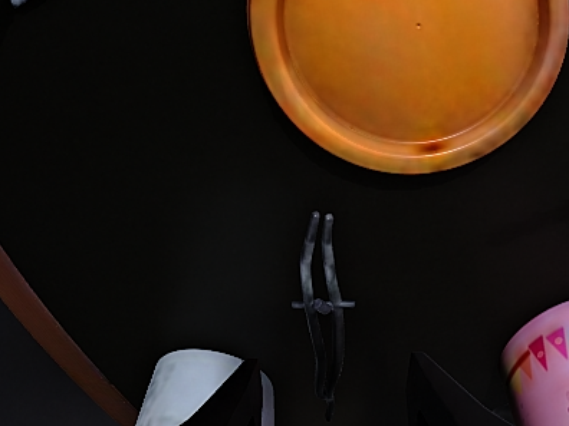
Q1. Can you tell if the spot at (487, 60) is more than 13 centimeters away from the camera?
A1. no

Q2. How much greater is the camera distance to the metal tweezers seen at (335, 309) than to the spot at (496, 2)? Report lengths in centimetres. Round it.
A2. About 7 centimeters further away.

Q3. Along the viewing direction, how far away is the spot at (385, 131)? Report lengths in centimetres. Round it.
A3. Roughly 11 centimeters.

